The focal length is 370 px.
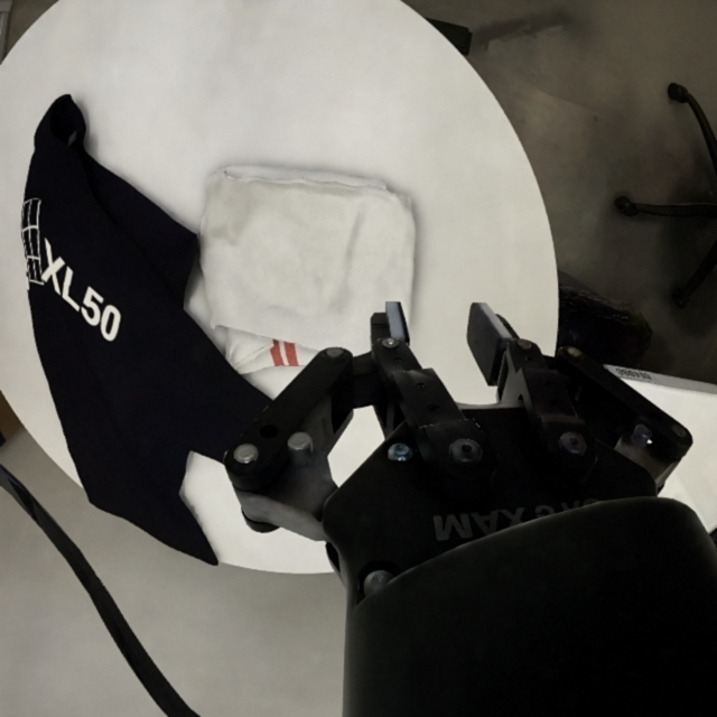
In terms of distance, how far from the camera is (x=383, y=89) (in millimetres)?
212

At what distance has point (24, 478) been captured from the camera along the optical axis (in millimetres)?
874

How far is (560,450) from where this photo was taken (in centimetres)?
6.9

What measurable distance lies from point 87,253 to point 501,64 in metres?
0.99

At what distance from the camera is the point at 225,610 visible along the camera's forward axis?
72.1 centimetres

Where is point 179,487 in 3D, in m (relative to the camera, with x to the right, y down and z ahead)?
(-0.263, 0.191, 0.477)

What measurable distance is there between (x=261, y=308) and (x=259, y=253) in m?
0.05

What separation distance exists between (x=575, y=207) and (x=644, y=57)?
0.55 m

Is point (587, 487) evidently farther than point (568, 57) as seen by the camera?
No

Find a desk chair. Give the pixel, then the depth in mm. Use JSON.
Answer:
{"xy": [627, 212], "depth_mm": 766}

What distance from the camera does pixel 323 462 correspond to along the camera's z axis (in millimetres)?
87

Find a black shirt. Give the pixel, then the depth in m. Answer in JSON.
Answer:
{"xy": [108, 254], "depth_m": 0.295}

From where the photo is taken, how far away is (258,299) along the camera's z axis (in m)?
0.30

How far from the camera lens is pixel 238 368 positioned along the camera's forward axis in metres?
0.35

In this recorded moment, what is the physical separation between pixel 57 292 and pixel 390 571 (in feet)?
1.50

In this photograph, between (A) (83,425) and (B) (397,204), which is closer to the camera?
(B) (397,204)

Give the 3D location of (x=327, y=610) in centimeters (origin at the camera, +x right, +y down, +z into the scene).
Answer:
(-7.6, 62.1, 76.3)

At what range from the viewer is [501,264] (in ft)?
0.88

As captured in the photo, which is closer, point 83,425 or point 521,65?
point 83,425
